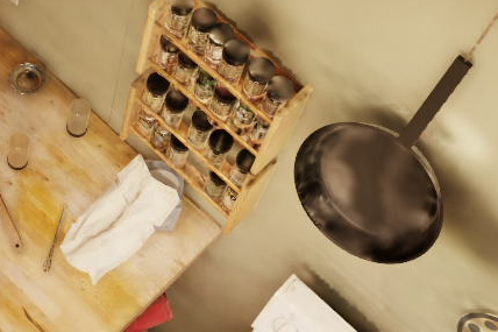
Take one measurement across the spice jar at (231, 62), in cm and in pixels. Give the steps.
Actual span ≈ 8.0 cm
Opposite edges: (225, 79), (240, 40)
Span in the image = sqrt((240 - 225)^2 + (79 - 40)^2) = 42 px
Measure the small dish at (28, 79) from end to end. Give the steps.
Actual span ≈ 9.3 cm
Opposite edges: (8, 78), (46, 78)
Span in the image = 46 - 8 = 38 px
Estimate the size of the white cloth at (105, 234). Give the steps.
Actual span ≈ 26.5 cm
Opposite edges: (75, 267), (157, 180)
Span in the image = sqrt((157 - 75)^2 + (267 - 180)^2) = 120 px
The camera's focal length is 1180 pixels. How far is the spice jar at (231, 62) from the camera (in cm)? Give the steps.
Distance = focal length * actual span / span in the image = 1180 * 8.0 / 42 = 224.8 cm
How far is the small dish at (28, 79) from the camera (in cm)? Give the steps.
Distance = focal length * actual span / span in the image = 1180 * 9.3 / 38 = 288.8 cm
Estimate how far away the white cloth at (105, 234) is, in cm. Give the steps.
Distance = focal length * actual span / span in the image = 1180 * 26.5 / 120 = 260.6 cm
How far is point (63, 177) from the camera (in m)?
2.78
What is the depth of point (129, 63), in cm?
259.5
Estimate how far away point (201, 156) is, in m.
2.43
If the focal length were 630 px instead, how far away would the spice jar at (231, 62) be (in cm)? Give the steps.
Distance = focal length * actual span / span in the image = 630 * 8.0 / 42 = 120.0 cm
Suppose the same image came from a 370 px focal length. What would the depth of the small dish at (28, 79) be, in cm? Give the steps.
Distance = focal length * actual span / span in the image = 370 * 9.3 / 38 = 90.6 cm
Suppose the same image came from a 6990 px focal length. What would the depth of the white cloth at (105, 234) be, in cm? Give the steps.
Distance = focal length * actual span / span in the image = 6990 * 26.5 / 120 = 1543.6 cm
